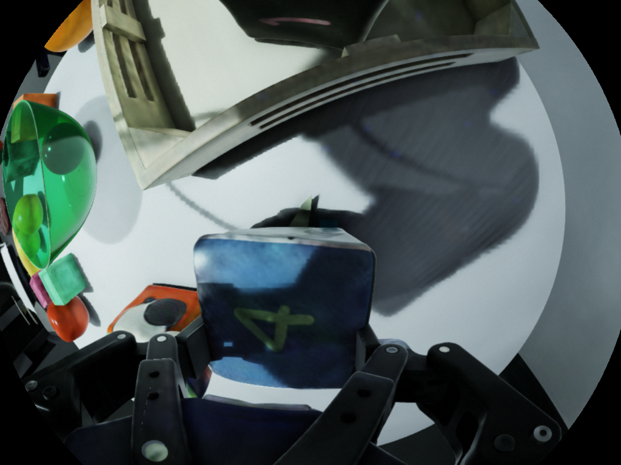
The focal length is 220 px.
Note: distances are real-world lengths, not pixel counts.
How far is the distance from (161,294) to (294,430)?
0.628 ft

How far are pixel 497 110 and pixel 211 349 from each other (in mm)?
265

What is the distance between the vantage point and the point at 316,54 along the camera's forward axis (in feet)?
0.38

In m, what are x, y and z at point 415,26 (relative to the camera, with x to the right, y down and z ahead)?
(0.077, -0.151, 0.101)

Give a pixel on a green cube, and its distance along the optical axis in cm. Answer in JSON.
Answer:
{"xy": [65, 275], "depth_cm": 16.5}

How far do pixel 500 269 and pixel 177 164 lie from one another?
295mm

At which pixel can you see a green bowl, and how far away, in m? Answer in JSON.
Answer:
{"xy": [66, 167], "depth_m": 0.087}

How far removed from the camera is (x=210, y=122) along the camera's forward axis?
87mm

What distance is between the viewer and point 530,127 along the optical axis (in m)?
0.12

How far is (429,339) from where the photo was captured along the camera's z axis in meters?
0.21

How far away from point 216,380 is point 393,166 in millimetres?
339

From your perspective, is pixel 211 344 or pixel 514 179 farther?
pixel 514 179

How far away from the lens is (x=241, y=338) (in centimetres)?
9.1

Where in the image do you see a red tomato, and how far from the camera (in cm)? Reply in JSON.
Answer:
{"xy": [77, 319], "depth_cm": 18.3}

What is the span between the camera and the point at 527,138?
5.05 inches

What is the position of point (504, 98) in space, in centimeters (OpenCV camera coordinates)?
(17.1, -11.7, 11.8)

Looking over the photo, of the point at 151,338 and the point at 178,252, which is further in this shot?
the point at 178,252

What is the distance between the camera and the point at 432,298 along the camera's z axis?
7.49 inches

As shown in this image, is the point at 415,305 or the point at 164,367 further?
the point at 415,305

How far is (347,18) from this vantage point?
7.0cm
